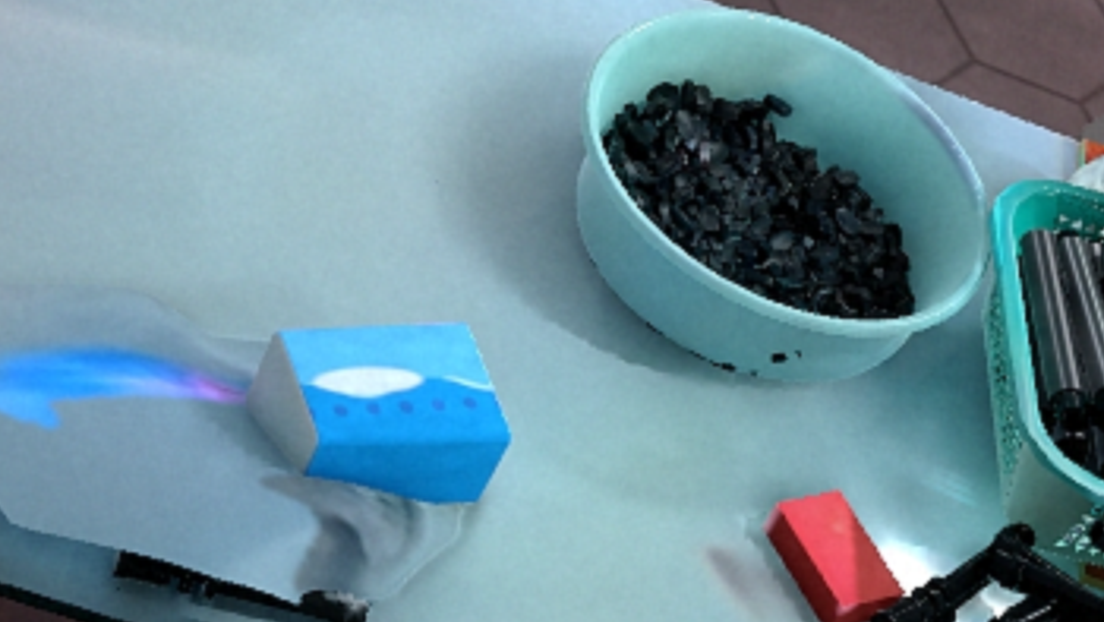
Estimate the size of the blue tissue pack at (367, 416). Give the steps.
Real size: about 14.8 cm
Opposite edges: (259, 421), (501, 410)
Apparent size = sqrt((501 - 259)^2 + (421 - 410)^2) = 242 px
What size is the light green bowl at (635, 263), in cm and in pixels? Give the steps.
Real size: about 29.7 cm
Opposite edges: (580, 103), (971, 299)
Apparent size = sqrt((971 - 580)^2 + (299 - 103)^2) = 437 px
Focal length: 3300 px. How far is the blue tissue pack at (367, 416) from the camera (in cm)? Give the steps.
Distance from the camera = focal length * real size / apparent size = 3300 * 14.8 / 242 = 201.8 cm
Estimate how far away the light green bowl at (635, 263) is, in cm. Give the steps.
Distance from the camera = focal length * real size / apparent size = 3300 * 29.7 / 437 = 224.3 cm
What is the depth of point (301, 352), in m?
2.013
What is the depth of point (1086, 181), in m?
2.476
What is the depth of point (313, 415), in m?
1.979
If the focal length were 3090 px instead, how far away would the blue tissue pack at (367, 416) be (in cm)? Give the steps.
Distance from the camera = focal length * real size / apparent size = 3090 * 14.8 / 242 = 189.0 cm
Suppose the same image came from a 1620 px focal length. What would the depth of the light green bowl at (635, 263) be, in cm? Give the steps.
Distance from the camera = focal length * real size / apparent size = 1620 * 29.7 / 437 = 110.1 cm
